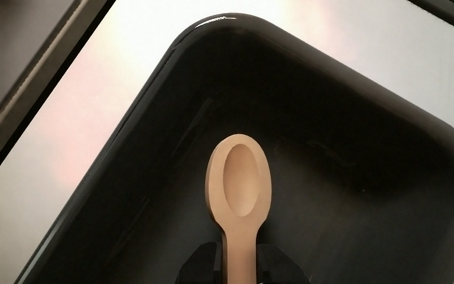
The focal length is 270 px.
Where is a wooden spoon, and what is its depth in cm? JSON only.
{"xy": [230, 195], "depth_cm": 14.1}
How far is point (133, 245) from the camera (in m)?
0.188
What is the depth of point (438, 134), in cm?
13.5
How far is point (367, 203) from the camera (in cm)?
18.4
